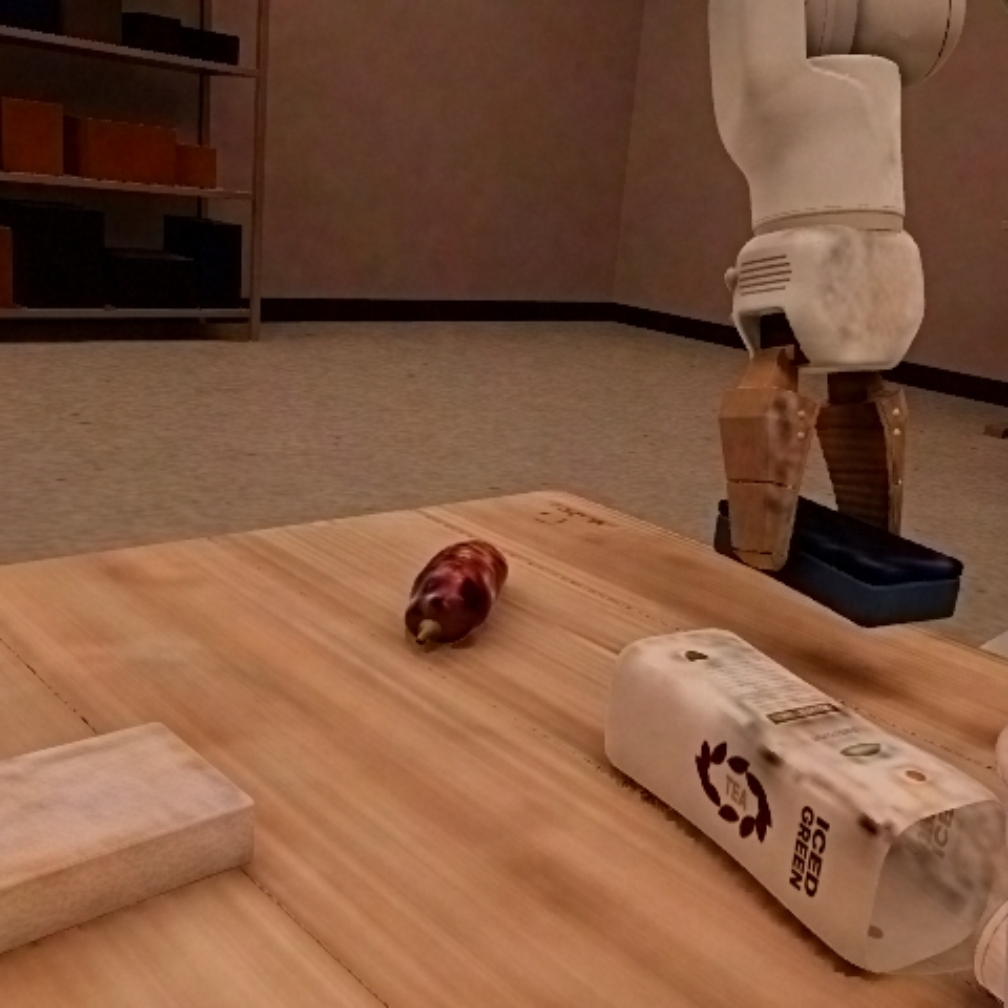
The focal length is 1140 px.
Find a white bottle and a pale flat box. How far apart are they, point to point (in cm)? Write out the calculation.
White bottle: pixel (922, 841), depth ≈ 35.6 cm
Pale flat box: pixel (78, 811), depth ≈ 37.5 cm
Offset across the image ≈ 27.2 cm
Depth offset = 37.5 - 35.6 = 1.9 cm
Total distance = √(offset across the image² + depth offset²) = √(27.2² + 1.9²) = 27.3 cm
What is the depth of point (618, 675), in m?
0.472
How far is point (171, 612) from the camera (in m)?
0.601
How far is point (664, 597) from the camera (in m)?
0.709
